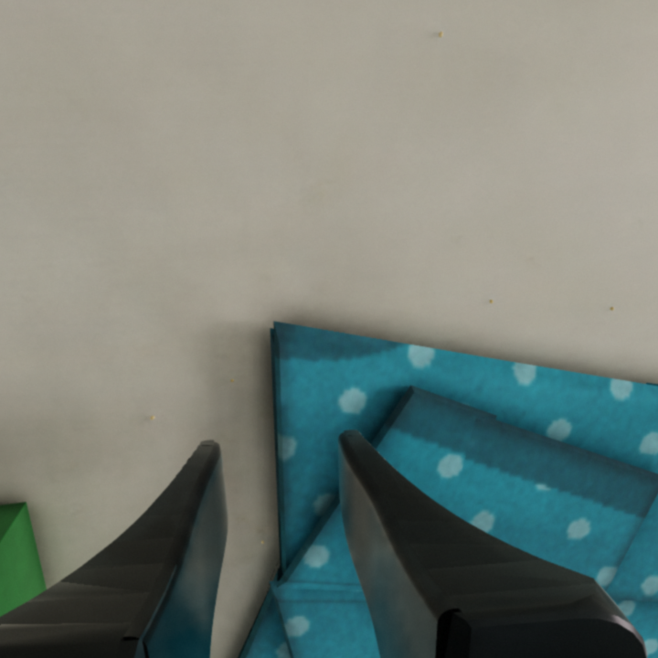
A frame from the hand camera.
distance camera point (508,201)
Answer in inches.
5.9 in
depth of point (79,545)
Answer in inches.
5.8 in
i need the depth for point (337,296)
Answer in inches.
5.7 in
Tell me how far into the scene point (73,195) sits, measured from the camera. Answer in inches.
4.8 in
